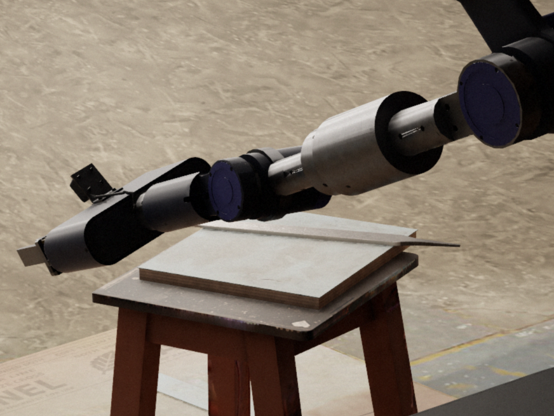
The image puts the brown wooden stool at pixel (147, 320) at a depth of 10.2 feet.
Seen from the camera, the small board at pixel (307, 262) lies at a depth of 10.3 feet.
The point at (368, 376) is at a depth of 10.5 feet.
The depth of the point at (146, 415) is 10.3 feet.
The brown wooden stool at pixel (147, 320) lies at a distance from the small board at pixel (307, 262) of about 0.7 feet.
